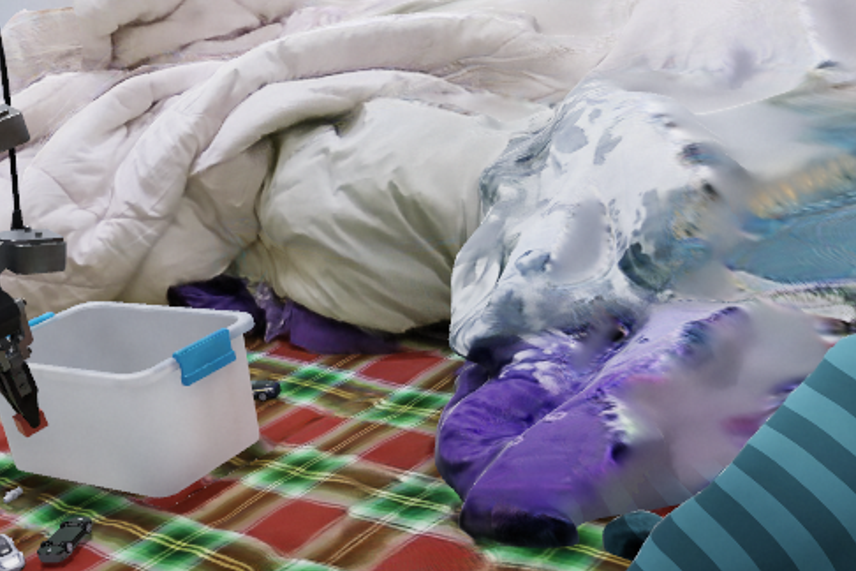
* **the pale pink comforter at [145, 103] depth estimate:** 5.4 feet
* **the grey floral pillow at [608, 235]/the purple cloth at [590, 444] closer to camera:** the purple cloth
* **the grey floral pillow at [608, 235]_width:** 0.9 feet
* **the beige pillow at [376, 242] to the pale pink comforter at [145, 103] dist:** 1.4 feet
